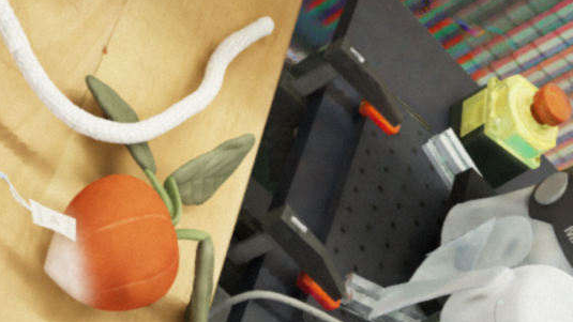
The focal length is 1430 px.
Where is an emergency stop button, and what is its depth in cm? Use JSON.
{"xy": [500, 121], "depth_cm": 141.7}
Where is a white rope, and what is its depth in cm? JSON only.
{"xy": [191, 107], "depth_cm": 95.6}
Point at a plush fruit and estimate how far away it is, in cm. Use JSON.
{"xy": [105, 257], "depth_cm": 83.0}
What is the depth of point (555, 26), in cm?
227.5
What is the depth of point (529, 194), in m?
1.237
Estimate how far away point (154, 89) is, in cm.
100.4
